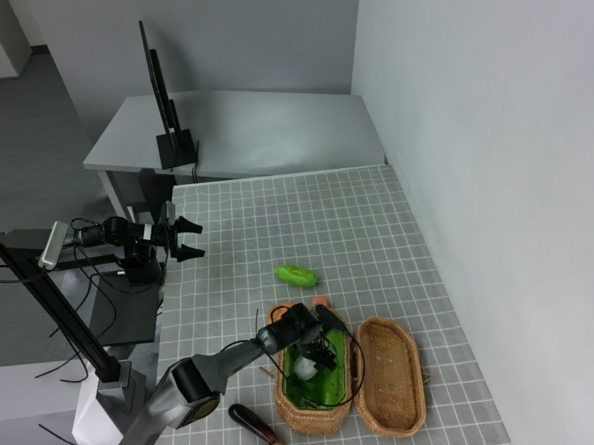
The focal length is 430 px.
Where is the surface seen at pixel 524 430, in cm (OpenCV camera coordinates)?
(47.2, 43.4, 93.4)

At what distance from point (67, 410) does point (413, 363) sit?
0.875 metres

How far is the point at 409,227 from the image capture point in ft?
4.651

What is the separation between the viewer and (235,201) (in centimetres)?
150.6

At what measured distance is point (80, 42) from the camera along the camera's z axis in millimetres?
1767

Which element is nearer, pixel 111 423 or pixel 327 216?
pixel 111 423

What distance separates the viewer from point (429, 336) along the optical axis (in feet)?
3.812

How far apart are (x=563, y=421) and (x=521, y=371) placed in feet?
0.416

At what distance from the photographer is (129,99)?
1965 millimetres

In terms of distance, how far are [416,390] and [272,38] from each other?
150.6 cm

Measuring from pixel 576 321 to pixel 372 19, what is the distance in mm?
1325

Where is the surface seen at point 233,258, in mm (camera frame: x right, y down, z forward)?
(-198, 111, 1342)

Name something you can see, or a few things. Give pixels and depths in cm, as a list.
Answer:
- brown wicker basket (393, 368): 106.5 cm
- purple eggplant (244, 414): 98.5 cm
- green cucumber (299, 279): 124.5 cm
- computer screen (167, 113): 153.5 cm

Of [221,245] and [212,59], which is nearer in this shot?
[221,245]

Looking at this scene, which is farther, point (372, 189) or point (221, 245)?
point (372, 189)

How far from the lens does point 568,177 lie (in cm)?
72.5

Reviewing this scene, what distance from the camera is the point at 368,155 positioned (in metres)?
1.668

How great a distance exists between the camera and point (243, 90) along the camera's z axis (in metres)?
2.042
